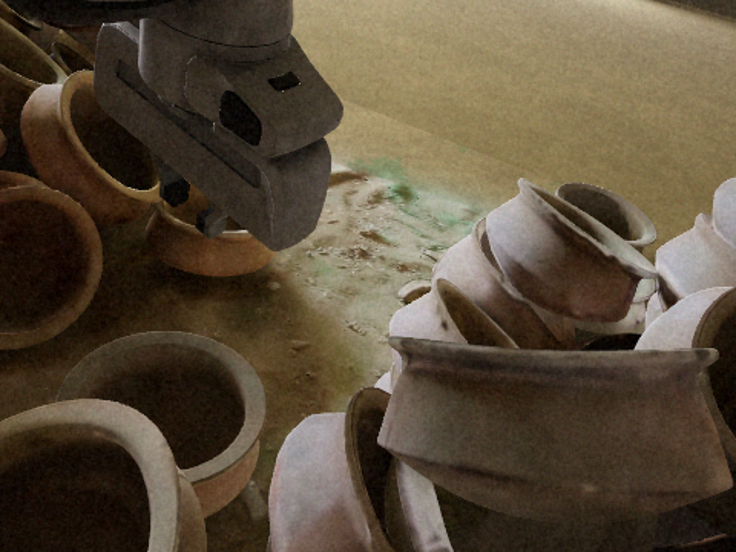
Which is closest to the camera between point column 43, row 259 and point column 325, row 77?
Point column 43, row 259
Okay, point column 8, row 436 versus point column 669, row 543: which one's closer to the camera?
Point column 8, row 436
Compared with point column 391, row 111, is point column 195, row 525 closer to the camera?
Yep
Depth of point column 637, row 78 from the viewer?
1829 mm
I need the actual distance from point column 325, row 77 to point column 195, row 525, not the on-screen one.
1069 mm
